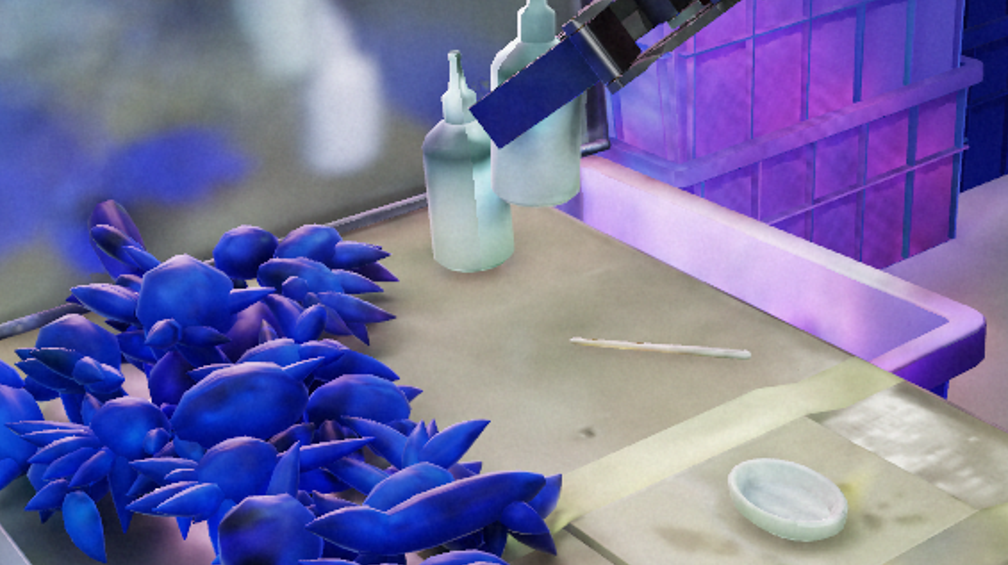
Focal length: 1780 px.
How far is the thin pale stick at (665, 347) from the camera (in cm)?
74.2
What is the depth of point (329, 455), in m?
0.586
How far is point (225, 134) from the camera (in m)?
0.796
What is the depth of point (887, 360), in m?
1.125
